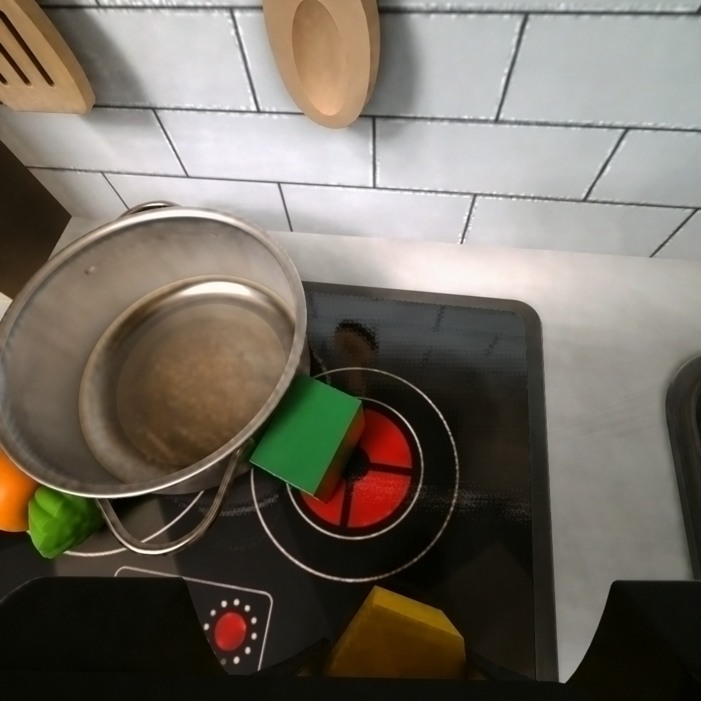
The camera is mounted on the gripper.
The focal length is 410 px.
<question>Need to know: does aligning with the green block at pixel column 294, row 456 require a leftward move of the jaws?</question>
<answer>yes</answer>
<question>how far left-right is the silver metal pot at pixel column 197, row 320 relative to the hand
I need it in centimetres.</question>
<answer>9.8 cm to the left, roughly.</answer>
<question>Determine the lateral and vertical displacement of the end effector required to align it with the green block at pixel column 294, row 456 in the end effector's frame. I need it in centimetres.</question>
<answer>It's 3.3 cm to the left and 5.6 cm up in the gripper's frame.</answer>
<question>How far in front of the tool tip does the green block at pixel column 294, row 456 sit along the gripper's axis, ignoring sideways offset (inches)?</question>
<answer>Close to 0.9 in.</answer>
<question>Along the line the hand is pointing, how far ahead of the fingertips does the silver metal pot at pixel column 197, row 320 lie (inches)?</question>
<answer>4.0 in in the pointing direction.</answer>
